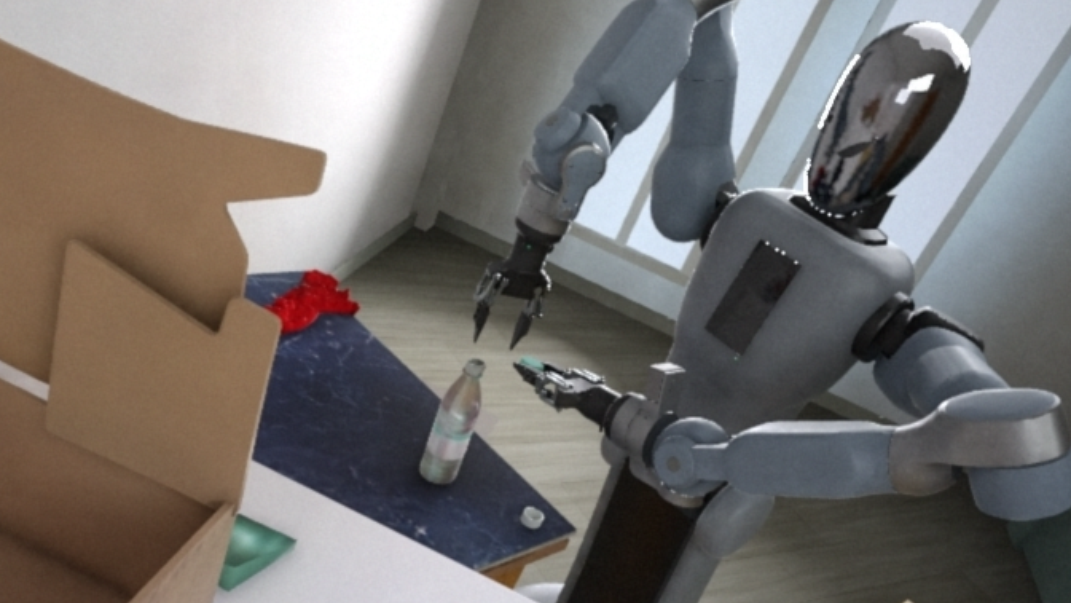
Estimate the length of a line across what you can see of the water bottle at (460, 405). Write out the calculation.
Real size ≈ 20.7 cm
Edges: (435, 483), (476, 359)
Size in the image = √((476 − 435)² + (483 − 359)²) = 131 px
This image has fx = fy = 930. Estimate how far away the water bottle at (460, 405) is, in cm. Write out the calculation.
Distance from the camera = focal length × real size ÷ size in the image = 930 × 20.7 ÷ 131 = 147.0 cm
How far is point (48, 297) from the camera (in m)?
0.49
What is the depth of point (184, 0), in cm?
178.0
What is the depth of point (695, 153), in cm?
134.3
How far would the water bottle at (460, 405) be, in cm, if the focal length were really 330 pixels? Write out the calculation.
Distance from the camera = focal length × real size ÷ size in the image = 330 × 20.7 ÷ 131 = 52.1 cm
